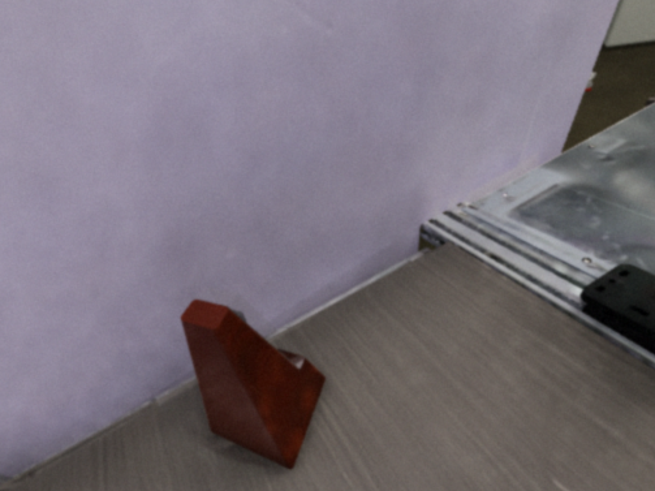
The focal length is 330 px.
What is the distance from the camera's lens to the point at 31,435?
34.4 centimetres

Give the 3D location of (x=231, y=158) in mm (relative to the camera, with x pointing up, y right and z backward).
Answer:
(88, -105, -328)

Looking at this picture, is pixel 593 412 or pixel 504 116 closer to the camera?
pixel 593 412

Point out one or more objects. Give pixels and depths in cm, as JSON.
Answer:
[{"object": "brown wedge-shaped block", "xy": [253, 375], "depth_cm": 25.9}]

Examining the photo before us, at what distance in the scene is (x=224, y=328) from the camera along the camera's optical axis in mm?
231

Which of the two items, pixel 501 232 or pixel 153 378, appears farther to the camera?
pixel 501 232

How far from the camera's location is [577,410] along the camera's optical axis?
34.3cm

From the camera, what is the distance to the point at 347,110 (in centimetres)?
38.0

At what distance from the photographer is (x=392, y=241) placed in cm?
55.1

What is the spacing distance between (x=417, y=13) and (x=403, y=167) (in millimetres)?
166

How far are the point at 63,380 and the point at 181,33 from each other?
401 millimetres

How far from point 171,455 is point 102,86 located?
1.224ft

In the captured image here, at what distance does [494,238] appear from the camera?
53.5cm

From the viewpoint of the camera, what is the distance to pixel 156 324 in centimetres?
37.3

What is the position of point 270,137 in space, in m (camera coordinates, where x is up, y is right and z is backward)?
(0.110, -0.067, -0.342)

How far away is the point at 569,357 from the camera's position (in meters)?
0.38

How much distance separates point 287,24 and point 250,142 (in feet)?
0.34

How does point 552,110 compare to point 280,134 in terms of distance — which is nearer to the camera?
point 280,134
